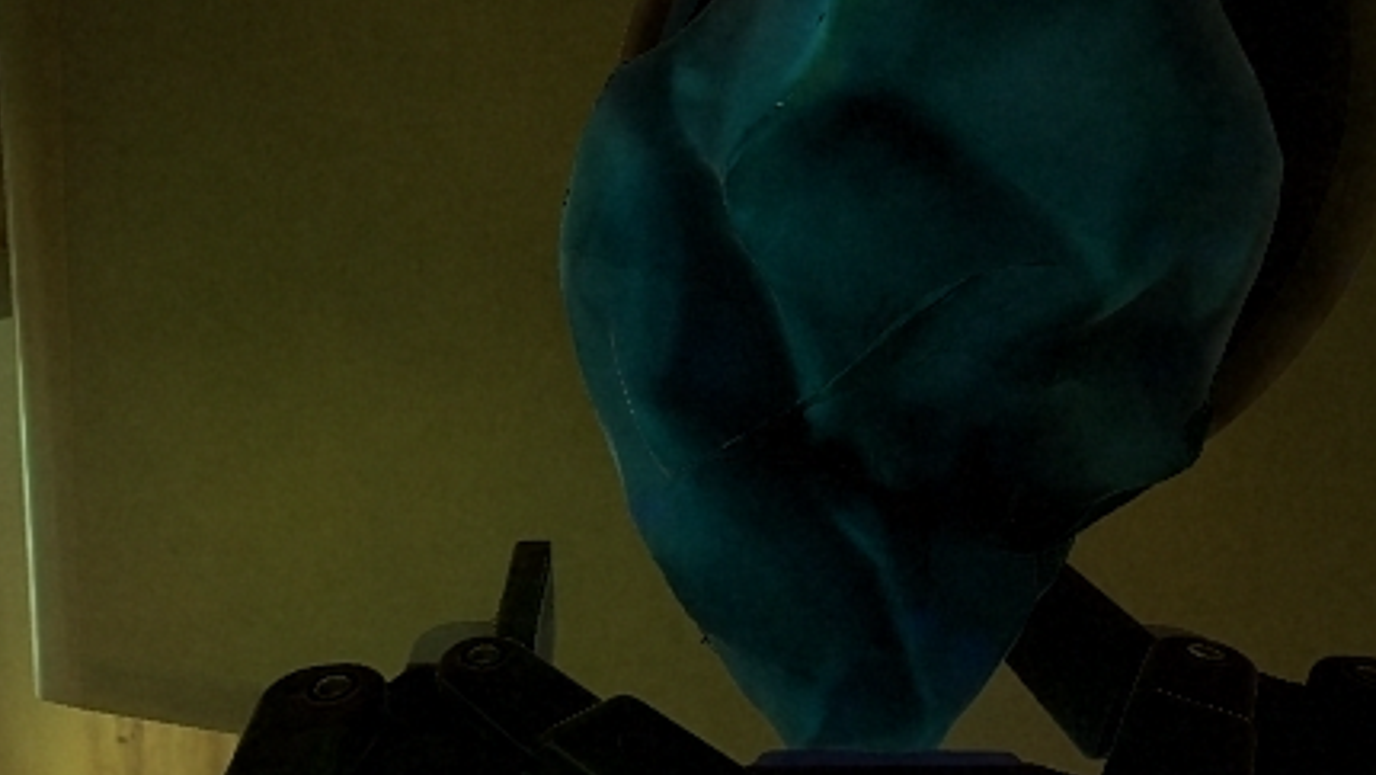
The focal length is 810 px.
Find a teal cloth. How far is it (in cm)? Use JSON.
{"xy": [1016, 273], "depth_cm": 8.1}
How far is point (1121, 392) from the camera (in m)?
0.098
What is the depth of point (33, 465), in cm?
26.2
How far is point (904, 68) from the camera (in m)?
0.074
